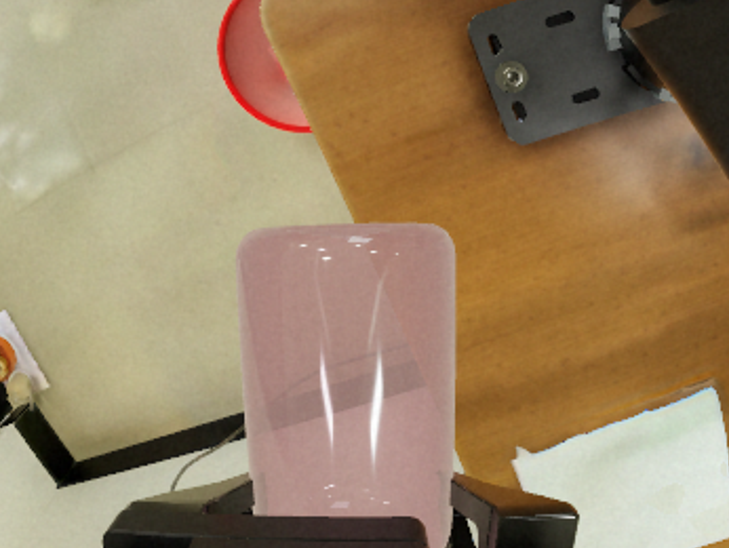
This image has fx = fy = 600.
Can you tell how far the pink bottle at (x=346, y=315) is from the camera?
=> Roughly 14.7 cm.
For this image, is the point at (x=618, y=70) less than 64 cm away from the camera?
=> Yep.
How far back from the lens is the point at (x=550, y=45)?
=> Roughly 27.3 cm.
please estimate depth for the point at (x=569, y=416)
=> Roughly 36.1 cm.
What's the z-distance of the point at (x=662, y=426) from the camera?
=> Roughly 35.6 cm.
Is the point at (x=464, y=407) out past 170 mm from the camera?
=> Yep.
